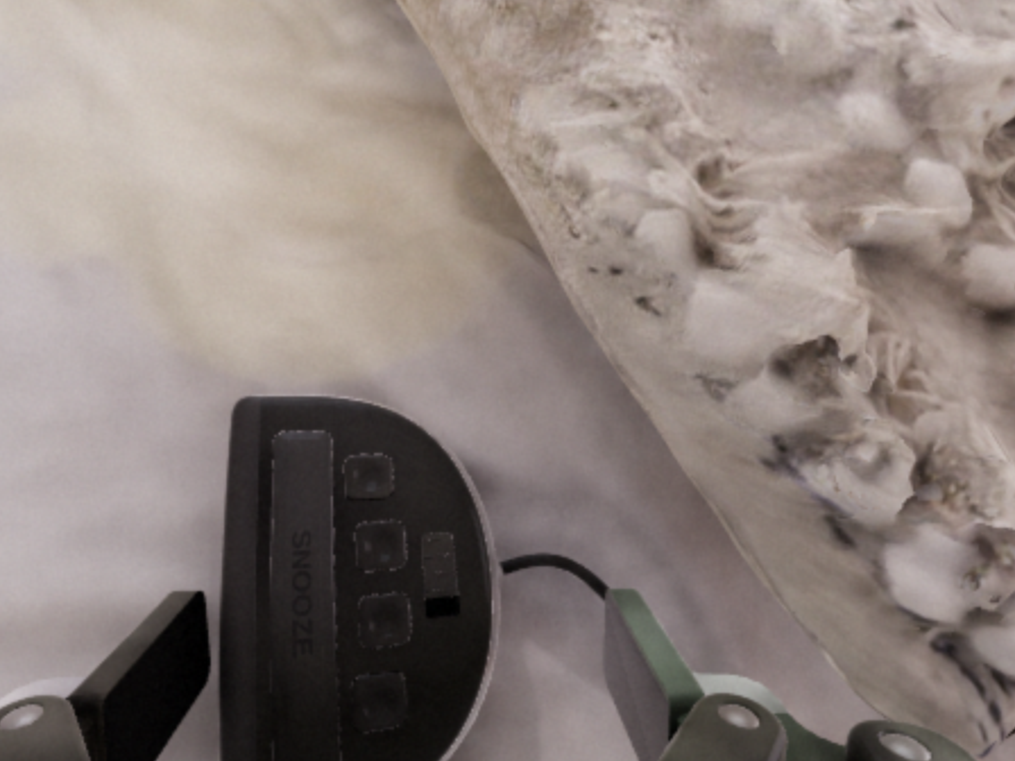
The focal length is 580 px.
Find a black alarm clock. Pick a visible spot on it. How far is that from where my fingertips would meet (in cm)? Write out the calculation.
Where the fingertips would meet: at (409, 601), depth ≈ 14.0 cm
Black alarm clock: at (356, 551), depth ≈ 12.6 cm
Forward = object depth - fingertip depth = 12.6 - 14.0 = -1.4 cm
Right of the fingertips ≈ -1.0 cm
Down from the fingertips ≈ -1.6 cm
Distance = sqrt(forward^2 + right^2 + down^2) = sqrt((-1.4)^2 + (-1.0)^2 + (-1.6)^2) = 2.3 cm
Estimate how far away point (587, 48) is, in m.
0.131
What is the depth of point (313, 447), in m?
0.131
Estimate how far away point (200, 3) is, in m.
0.256
